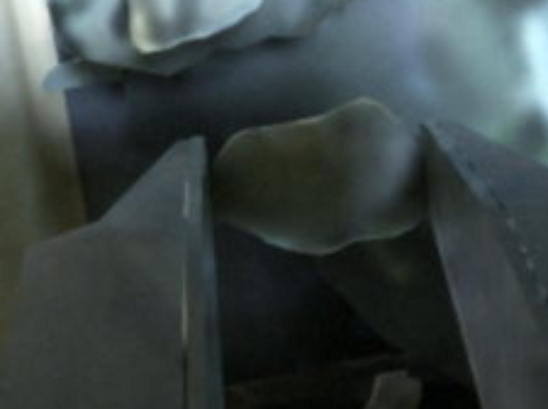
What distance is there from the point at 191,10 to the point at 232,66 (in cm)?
2.2

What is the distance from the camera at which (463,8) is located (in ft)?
0.516

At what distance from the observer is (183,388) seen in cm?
8.7

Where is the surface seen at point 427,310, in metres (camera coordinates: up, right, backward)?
(-0.011, 0.017, -0.165)

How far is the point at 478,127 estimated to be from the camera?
0.522ft

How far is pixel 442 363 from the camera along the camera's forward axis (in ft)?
0.543

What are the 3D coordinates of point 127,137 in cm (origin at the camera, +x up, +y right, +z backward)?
(0.8, -1.8, -17.9)

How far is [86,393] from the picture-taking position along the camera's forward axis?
8.7 cm

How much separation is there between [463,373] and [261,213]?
39 mm

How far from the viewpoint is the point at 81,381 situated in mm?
88

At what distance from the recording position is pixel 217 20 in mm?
142

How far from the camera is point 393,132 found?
0.447ft

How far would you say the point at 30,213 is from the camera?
0.553 ft

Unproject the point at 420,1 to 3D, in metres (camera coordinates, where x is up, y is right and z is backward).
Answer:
(0.021, 0.015, -0.158)
